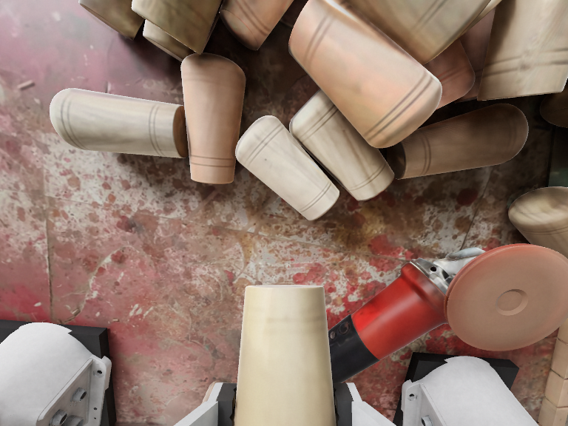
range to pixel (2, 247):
31.7 cm
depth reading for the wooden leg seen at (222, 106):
22.2 cm
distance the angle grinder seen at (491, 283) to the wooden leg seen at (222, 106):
32.9 cm
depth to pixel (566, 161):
29.0 cm
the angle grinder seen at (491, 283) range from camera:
21.7 cm
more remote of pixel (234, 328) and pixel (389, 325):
Pixel (234, 328)
